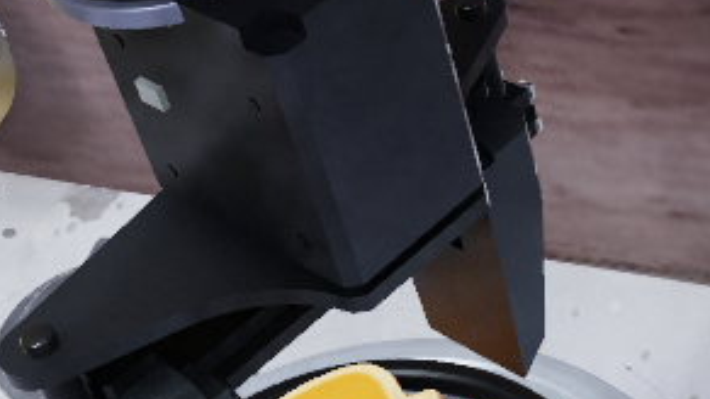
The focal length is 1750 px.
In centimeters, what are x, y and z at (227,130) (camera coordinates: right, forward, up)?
(-1.7, 24.0, 0.9)

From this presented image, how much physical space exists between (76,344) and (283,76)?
57mm

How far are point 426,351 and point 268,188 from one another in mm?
159

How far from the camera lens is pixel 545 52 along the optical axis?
38.6 cm

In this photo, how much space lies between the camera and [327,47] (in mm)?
222

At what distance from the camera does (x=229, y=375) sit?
0.896 feet

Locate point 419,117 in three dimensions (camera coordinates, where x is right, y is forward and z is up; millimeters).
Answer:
(9, 239, 11)

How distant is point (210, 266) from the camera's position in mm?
257

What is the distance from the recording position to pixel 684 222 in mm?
398

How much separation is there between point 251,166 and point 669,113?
16.3 centimetres

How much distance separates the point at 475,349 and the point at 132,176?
0.178 meters

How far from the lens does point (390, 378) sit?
349mm

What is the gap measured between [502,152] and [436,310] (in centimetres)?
5.0

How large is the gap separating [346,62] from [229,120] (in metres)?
0.021

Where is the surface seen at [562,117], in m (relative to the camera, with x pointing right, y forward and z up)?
(0.047, 0.395, 0.019)

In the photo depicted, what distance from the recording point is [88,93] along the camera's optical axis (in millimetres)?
465

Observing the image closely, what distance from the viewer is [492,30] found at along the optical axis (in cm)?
28.5

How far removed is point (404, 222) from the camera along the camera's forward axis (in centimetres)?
24.4
